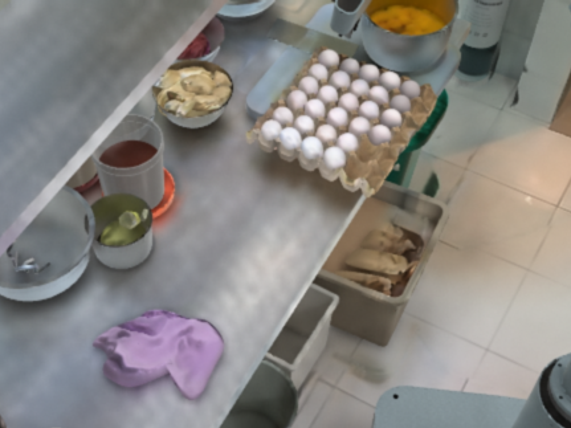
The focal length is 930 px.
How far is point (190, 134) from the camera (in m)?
1.99
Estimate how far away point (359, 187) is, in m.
1.80
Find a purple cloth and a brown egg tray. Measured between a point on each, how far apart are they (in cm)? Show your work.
Purple cloth: at (168, 346), depth ≈ 165.4 cm
Brown egg tray: at (367, 158), depth ≈ 186.4 cm
Gap in the image plane ≈ 52.5 cm
Depth gap = 186.4 - 165.4 = 21.0 cm
Distance = √(gap in the image plane² + depth gap²) = √(52.5² + 21.0²) = 56.5 cm
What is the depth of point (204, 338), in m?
1.67
